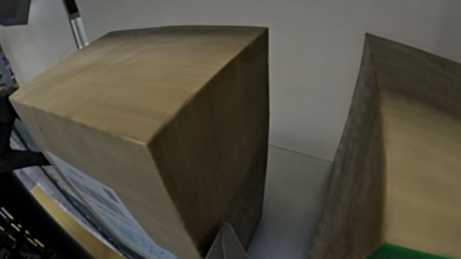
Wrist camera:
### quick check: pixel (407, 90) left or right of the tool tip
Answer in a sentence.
For alignment with pixel (407, 90), the direction of travel is right.

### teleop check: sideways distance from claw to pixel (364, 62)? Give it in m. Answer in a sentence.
The side-to-side move that centers the gripper on pixel (364, 62) is 0.126 m to the right.

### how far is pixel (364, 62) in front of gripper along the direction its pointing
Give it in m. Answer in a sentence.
Only counting the approach direction, pixel (364, 62) is forward of the fingertip plane by 0.108 m.

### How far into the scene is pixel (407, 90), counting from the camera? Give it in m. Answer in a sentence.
The range from the camera to pixel (407, 90) is 0.094 m.

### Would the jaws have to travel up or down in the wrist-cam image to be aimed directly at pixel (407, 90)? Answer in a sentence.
For the jaws to point directly at pixel (407, 90), the camera frame direction is up.

